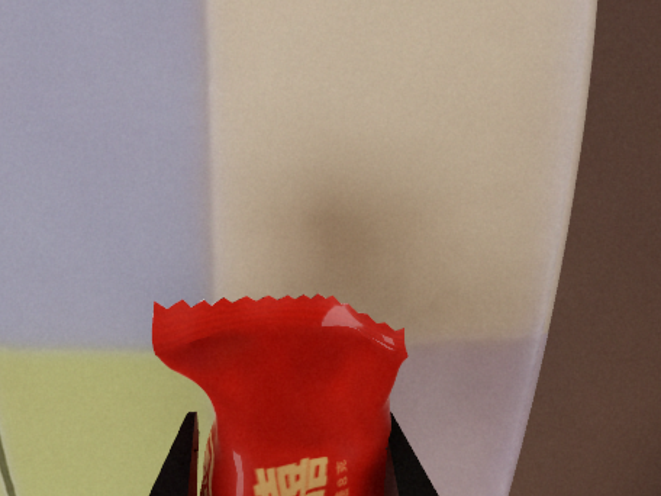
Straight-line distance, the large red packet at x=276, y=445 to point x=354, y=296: 0.084m.
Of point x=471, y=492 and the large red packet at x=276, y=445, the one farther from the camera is point x=471, y=492.
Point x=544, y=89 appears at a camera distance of 0.165m.
